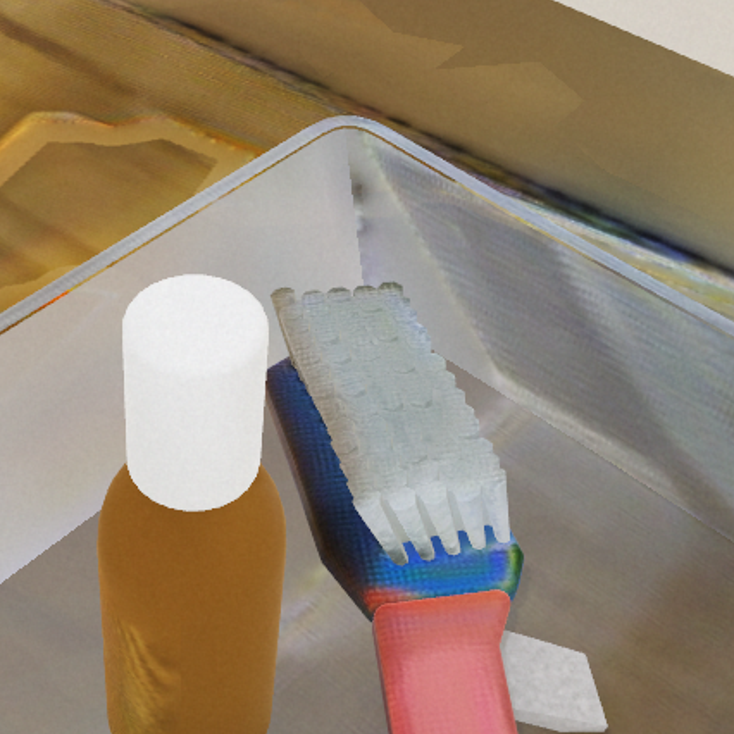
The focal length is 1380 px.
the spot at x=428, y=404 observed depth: 11.6 inches.
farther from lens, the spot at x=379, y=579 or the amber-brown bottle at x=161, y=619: The spot at x=379, y=579.
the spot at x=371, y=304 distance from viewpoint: 12.5 inches.
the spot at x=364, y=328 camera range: 12.3 inches.
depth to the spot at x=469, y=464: 11.2 inches.
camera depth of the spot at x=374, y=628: 11.0 inches.
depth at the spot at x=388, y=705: 10.5 inches.
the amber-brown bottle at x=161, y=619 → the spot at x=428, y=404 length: 3.7 inches.
